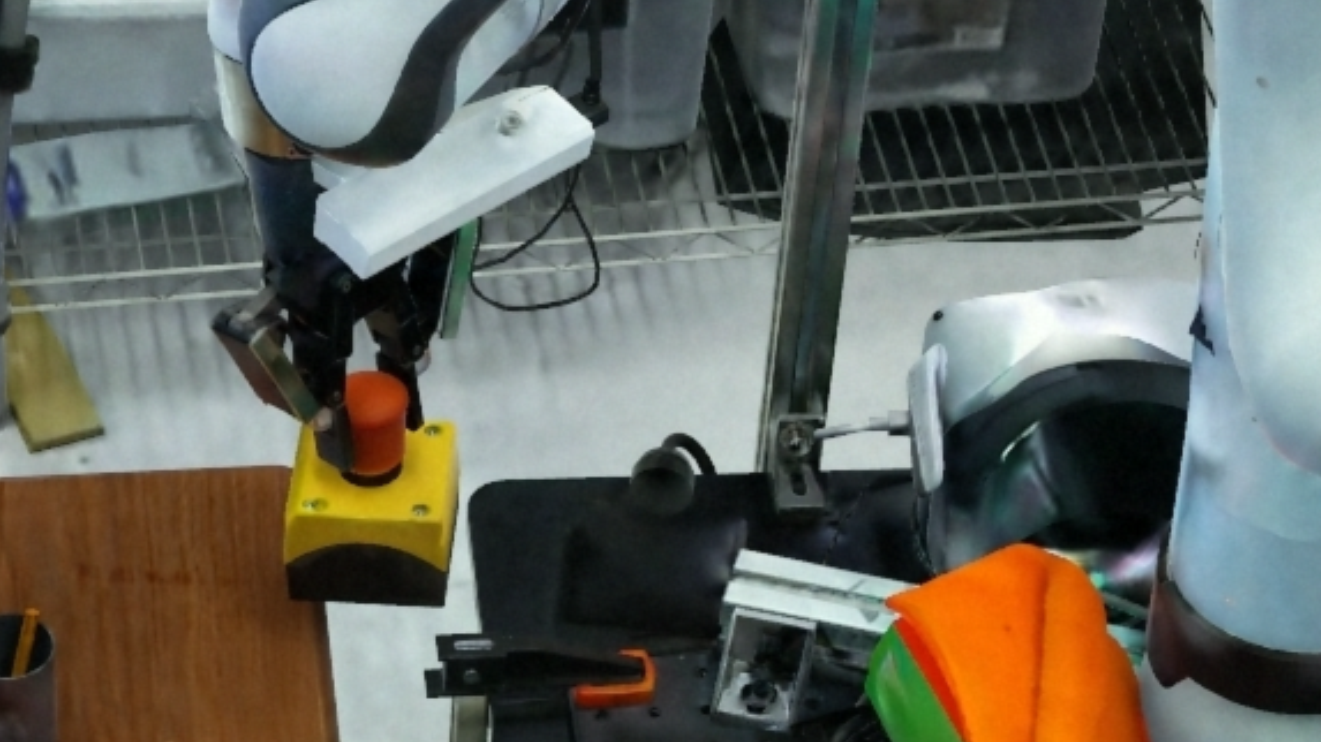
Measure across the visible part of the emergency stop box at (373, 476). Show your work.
Physical span: about 11.3 cm
Edge pixels: (366, 603), (380, 371)
Span in pixels = sqrt((380 - 366)^2 + (603 - 371)^2) = 232 px
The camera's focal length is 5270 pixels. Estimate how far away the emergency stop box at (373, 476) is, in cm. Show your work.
Distance from the camera = focal length * physical span / span in pixels = 5270 * 11.3 / 232 = 256.7 cm
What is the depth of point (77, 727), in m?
2.451
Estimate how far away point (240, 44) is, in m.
2.203
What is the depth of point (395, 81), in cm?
217.0
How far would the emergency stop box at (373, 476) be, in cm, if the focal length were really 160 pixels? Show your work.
Distance from the camera = focal length * physical span / span in pixels = 160 * 11.3 / 232 = 7.8 cm
